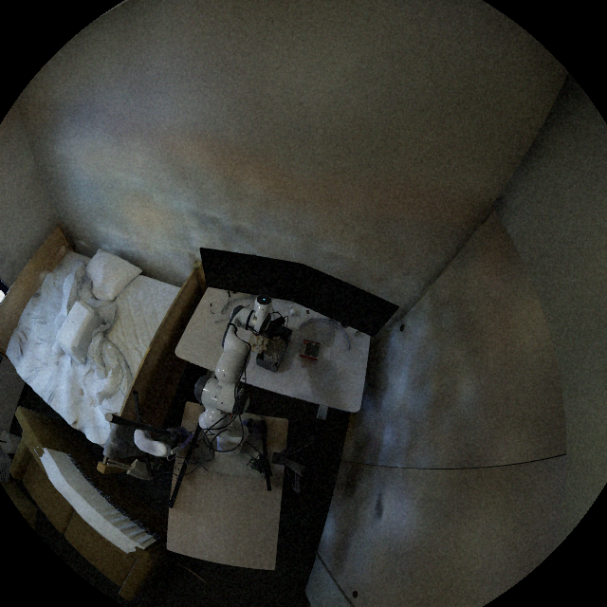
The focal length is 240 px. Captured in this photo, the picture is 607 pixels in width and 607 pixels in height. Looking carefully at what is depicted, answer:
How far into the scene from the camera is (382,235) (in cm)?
124.2

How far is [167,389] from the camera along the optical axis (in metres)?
1.648

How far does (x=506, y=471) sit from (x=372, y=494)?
1.027 meters

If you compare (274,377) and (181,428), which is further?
(274,377)

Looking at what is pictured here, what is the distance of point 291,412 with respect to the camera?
2168 mm

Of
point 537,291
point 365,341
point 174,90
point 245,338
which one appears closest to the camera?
point 537,291

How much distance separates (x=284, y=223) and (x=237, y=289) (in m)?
0.566

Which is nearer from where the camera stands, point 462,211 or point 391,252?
point 462,211

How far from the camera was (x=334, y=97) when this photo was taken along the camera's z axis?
72.1 cm

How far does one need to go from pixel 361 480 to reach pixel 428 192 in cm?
186.9

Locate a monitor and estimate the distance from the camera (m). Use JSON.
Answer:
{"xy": [281, 282], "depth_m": 1.511}

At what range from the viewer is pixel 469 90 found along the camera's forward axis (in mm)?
516

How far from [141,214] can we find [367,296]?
173.0 cm

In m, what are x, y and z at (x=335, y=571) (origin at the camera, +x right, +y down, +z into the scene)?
(0.231, 1.947, 0.970)

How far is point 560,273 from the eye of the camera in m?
0.458

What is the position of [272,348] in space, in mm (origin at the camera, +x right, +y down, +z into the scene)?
(-204, 298, 1579)

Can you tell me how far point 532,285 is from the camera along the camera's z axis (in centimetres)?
60.0

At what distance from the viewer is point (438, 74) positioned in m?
0.515
